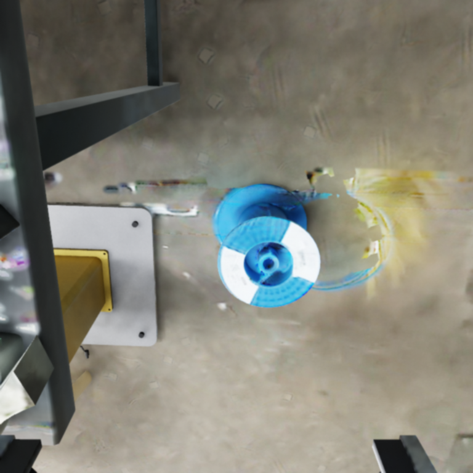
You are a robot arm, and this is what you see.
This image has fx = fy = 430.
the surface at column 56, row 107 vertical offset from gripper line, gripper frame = Up: 72 millimeters
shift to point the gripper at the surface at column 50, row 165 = Left: 144 millimeters and up: 31 millimeters
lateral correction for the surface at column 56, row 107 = Left
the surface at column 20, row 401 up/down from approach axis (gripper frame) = Down: 61 millimeters
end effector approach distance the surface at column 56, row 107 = 305 millimeters
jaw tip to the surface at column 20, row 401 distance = 144 millimeters
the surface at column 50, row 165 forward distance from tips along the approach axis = 240 millimeters
